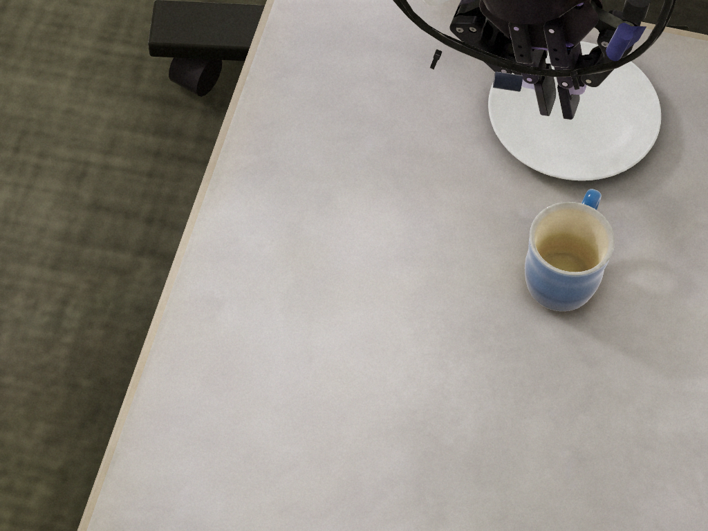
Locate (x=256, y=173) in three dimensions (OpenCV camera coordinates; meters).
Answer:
(-0.078, -0.074, 1.240)

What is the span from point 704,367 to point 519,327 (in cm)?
14.1

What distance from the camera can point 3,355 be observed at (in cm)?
164.6

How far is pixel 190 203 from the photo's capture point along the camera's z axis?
1.749m

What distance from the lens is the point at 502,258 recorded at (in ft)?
3.951

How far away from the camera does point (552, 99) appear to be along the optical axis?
1133 mm

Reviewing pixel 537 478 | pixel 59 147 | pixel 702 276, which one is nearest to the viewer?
pixel 537 478

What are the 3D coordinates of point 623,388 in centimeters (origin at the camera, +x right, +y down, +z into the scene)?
(20.1, 9.2, 114.9)

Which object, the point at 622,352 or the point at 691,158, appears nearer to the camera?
the point at 622,352

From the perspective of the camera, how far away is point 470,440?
112.5 cm

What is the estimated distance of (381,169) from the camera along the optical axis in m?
1.244

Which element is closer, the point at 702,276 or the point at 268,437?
the point at 268,437

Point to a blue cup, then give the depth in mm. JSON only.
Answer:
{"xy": [554, 253], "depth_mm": 1194}

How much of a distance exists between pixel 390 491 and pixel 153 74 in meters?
0.874

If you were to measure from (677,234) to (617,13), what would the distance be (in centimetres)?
24.1

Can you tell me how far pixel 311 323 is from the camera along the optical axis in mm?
1171

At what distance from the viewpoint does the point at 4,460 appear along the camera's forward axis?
158.6 centimetres

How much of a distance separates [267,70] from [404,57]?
0.382 feet
